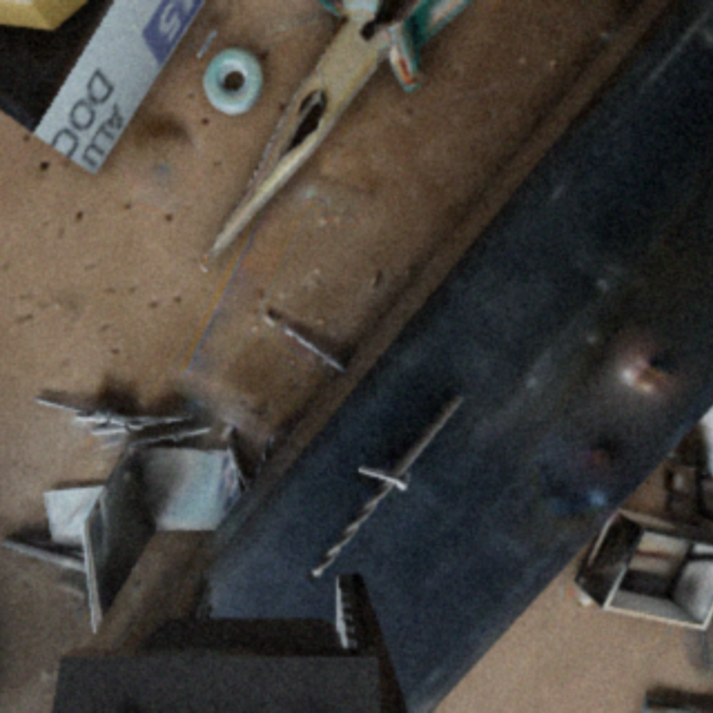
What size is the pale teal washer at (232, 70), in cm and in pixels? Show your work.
Physical size ≈ 2.7 cm
Edges: (232, 47), (232, 113)
Size in pixels = 113 - 47 = 66 px
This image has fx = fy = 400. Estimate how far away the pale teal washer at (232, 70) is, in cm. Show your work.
Distance from the camera = focal length * physical size / size in pixels = 400 * 2.7 / 66 = 16.4 cm
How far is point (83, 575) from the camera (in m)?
0.200
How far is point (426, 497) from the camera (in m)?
0.149
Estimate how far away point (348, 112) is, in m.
0.177
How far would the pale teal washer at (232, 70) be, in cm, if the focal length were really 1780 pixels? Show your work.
Distance from the camera = focal length * physical size / size in pixels = 1780 * 2.7 / 66 = 72.8 cm
